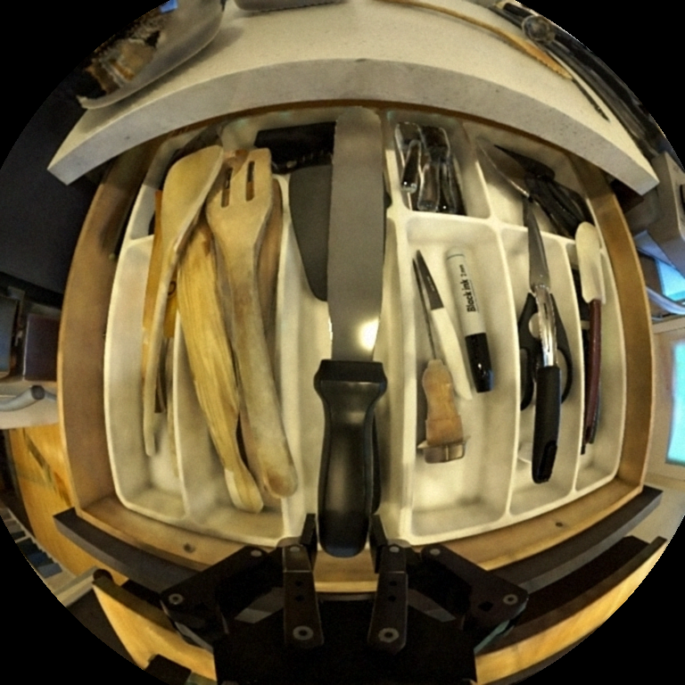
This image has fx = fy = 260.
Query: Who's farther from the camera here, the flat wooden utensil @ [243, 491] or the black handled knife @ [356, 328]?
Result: The flat wooden utensil
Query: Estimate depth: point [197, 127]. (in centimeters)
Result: 26.6 centimeters
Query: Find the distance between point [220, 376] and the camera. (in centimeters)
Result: 19.4 centimeters
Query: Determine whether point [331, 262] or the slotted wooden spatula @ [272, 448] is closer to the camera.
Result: Point [331, 262]
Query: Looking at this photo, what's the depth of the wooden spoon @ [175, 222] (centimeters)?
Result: 17.0 centimeters
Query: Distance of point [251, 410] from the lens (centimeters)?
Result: 16.6 centimeters
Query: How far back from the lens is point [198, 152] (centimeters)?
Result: 15.9 centimeters
